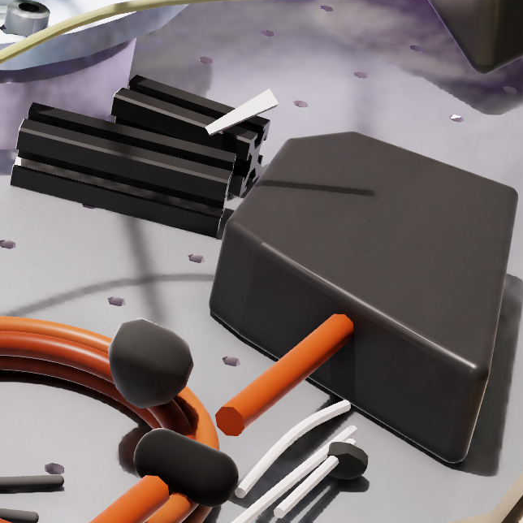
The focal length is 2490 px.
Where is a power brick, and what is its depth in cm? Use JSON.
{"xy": [412, 257], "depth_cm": 69.5}
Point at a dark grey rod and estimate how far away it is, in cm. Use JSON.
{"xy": [56, 481], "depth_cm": 61.3}
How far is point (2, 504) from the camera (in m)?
0.604
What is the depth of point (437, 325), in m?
0.664
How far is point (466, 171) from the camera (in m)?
0.752
